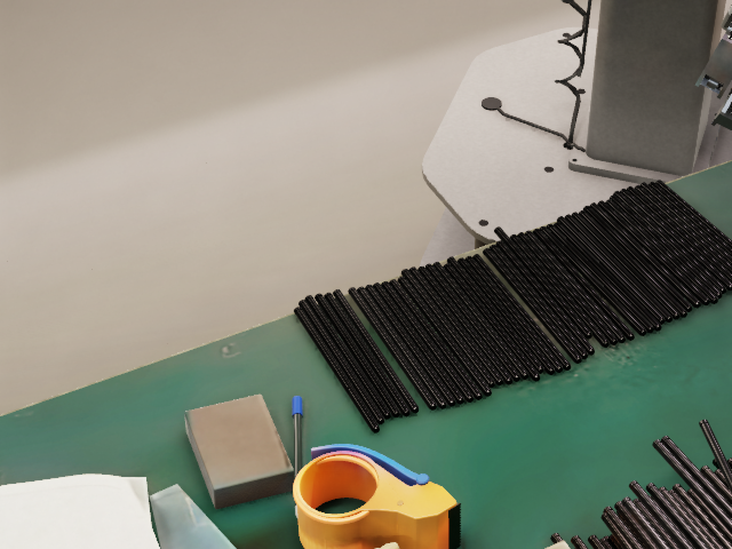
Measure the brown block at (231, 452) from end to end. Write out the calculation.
Actual size ≈ 7.2 cm
Opposite edges: (199, 465), (278, 435)
Size in pixels = √((278 − 199)² + (465 − 435)²) = 85 px
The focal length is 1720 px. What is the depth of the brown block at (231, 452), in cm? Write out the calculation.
Depth = focal length × actual size / size in pixels = 1720 × 7.2 / 85 = 145.7 cm
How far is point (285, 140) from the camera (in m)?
3.003
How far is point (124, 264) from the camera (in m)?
2.749
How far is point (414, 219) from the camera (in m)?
2.836
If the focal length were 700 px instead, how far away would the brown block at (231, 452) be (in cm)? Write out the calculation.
Depth = focal length × actual size / size in pixels = 700 × 7.2 / 85 = 59.3 cm
